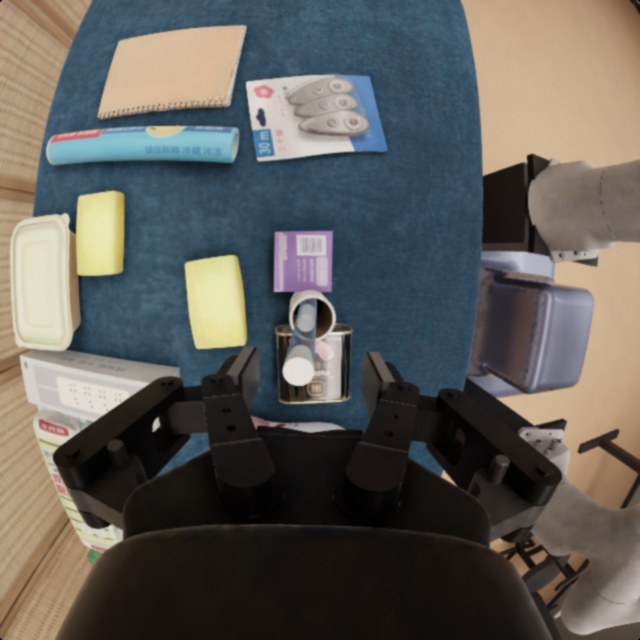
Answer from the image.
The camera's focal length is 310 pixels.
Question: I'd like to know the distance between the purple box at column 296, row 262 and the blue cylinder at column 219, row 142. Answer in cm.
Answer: about 17.2 centimetres

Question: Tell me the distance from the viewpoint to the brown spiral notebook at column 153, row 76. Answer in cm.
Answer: about 30.2 centimetres

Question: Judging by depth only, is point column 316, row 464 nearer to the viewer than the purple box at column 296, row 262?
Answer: yes

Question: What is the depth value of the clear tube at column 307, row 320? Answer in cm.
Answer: about 28.0 centimetres

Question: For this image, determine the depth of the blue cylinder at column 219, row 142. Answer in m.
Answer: about 0.309 metres

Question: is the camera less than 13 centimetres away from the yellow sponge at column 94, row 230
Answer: no

